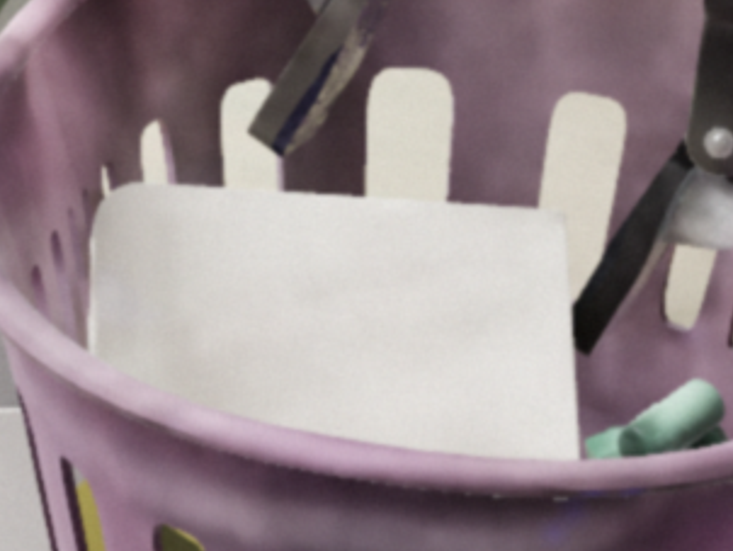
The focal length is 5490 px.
I'd like to know which is nearer the camera: the surface at 425,8 or the surface at 629,513.
Answer: The surface at 629,513
depth of the surface at 396,127
[centimetres]
Answer: 104.0 centimeters
does the surface at 343,219 exceed 64 centimeters in distance from the camera
Answer: Yes
Depth reading at the surface at 175,212 (centimetres)?
Answer: 86.9 centimeters
